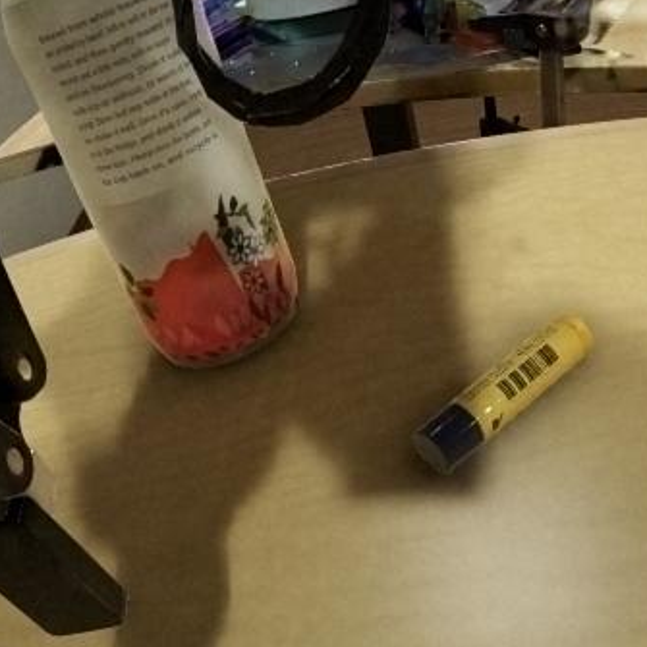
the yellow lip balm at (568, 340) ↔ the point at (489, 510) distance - 6 centimeters.
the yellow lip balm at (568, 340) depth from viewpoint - 23 centimeters.
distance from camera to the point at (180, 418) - 28 centimeters.
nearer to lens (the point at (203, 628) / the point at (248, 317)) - The point at (203, 628).
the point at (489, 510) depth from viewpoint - 20 centimeters.
